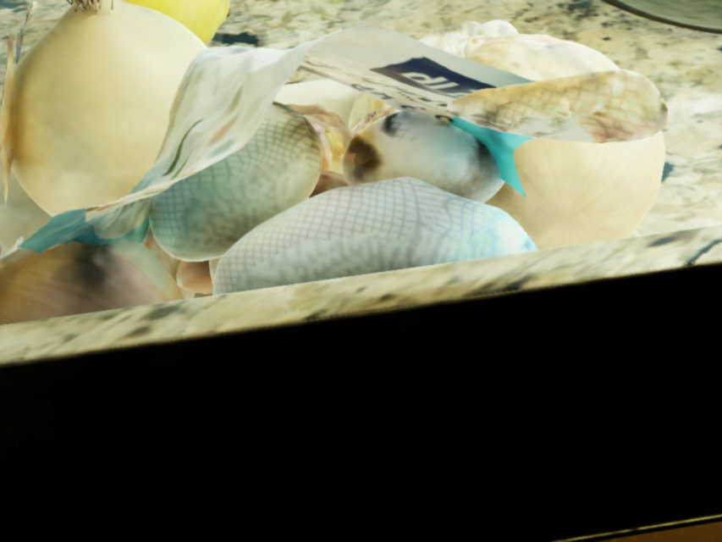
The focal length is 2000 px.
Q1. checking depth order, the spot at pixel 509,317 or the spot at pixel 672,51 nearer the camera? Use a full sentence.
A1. Of the spot at pixel 509,317 and the spot at pixel 672,51, nearest the camera position is the spot at pixel 509,317.

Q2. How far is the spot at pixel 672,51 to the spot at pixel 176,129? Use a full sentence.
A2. The straight-line distance between the spot at pixel 672,51 and the spot at pixel 176,129 is 38.1 centimeters.

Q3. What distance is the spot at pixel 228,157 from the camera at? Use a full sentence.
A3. Along the camera's viewing axis, the spot at pixel 228,157 is 66.1 centimeters out.

